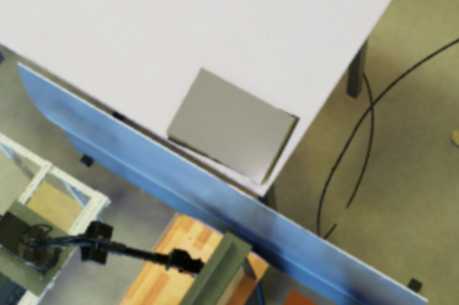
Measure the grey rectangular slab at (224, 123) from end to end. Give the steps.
Real span ~ 31.2 cm
Opposite edges: (181, 101), (281, 153)
Apparent span = sqrt((281 - 181)**2 + (153 - 101)**2) = 113 px
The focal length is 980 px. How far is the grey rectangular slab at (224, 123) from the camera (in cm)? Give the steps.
Distance from the camera = focal length * real span / apparent span = 980 * 31.2 / 113 = 270.6 cm
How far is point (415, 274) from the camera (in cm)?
321.6
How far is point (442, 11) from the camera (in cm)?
347.3
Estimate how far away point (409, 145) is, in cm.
334.3
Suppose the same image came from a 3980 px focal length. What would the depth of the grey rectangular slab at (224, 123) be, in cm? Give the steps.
Distance from the camera = focal length * real span / apparent span = 3980 * 31.2 / 113 = 1098.9 cm
